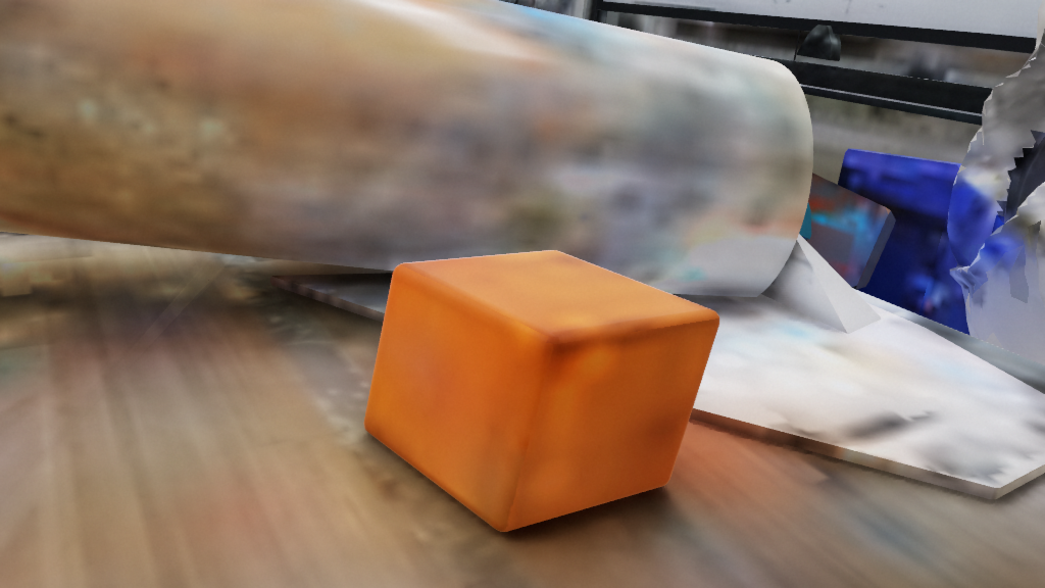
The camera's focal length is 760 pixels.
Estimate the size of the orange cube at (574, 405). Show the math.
Actual size ≈ 8.6 cm
Endpoints: (378, 343), (682, 440)
Apparent size = √((682 − 378)² + (440 − 343)²) = 319 px
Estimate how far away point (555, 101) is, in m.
0.28
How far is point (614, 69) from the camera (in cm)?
29.6
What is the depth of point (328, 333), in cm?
28.2
